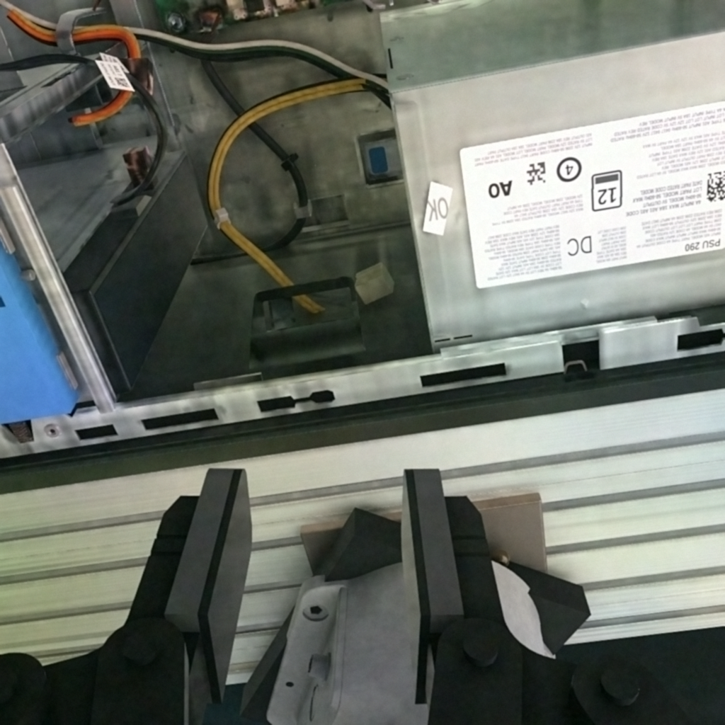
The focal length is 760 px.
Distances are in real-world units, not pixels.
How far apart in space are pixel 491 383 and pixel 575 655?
5.857ft

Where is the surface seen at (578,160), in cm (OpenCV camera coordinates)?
(6.0, -5.6, 21.0)

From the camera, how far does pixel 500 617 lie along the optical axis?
120 millimetres

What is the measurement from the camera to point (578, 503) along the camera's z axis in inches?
19.82

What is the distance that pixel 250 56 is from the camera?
32.5cm

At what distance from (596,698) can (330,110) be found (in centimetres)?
30.3

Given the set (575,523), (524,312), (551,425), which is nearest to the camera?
(524,312)

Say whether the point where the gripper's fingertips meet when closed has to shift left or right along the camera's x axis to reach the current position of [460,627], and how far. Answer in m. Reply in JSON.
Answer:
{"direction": "right", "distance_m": 0.022}

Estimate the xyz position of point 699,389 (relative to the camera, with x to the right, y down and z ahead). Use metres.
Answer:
(0.104, 0.008, 0.233)

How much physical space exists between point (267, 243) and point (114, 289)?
146 mm

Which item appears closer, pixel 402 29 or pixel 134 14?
pixel 402 29

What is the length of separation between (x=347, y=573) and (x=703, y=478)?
0.762 feet

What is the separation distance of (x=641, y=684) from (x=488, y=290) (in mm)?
144

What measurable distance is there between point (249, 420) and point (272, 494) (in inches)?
10.43

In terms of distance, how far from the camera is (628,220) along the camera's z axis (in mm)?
220

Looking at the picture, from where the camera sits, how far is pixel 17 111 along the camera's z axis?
214 millimetres

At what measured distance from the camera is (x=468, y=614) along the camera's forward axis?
0.394ft

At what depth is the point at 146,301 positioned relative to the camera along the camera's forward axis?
277 millimetres

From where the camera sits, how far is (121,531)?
505 millimetres

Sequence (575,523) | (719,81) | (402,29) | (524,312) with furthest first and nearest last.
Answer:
(575,523) → (402,29) → (524,312) → (719,81)

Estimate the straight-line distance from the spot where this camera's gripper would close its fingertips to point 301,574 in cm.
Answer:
39.8

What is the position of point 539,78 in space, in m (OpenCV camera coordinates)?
(0.047, -0.074, 0.199)

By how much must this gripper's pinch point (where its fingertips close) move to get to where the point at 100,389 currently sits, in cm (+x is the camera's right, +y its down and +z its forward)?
(-7.6, -2.3, 9.4)

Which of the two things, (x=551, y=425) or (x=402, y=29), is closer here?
(x=402, y=29)

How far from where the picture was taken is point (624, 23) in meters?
0.220

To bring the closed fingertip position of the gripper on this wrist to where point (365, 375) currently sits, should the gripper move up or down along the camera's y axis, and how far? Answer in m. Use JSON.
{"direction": "up", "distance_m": 0.027}

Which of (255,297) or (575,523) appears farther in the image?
(575,523)
